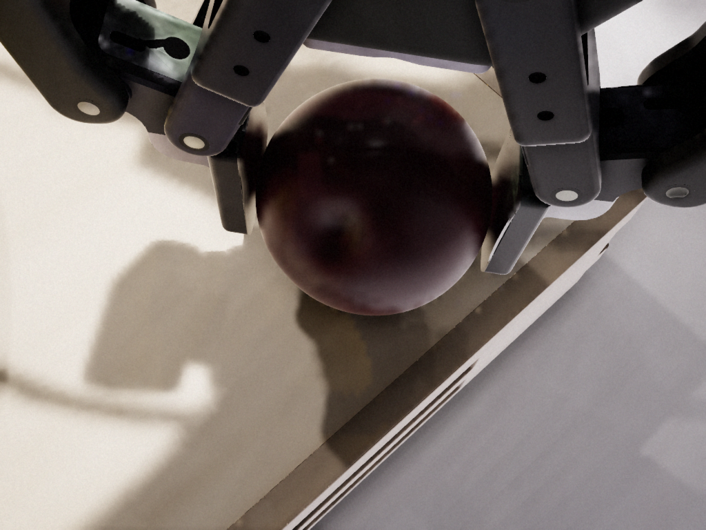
1. How far is the spot at pixel (113,290) beyond the toy plum at (364,218) as seen from the camera?
1.8 in
2. How far from the camera would you say the spot at pixel (337,373) is?
7.7 in
3. How far is the spot at pixel (98,459) from where the picture was taken?
7.2 in
4. If you measured straight from the toy plum at (364,218) to the spot at pixel (337,373) with a ruler, what would you get?
2.1 in
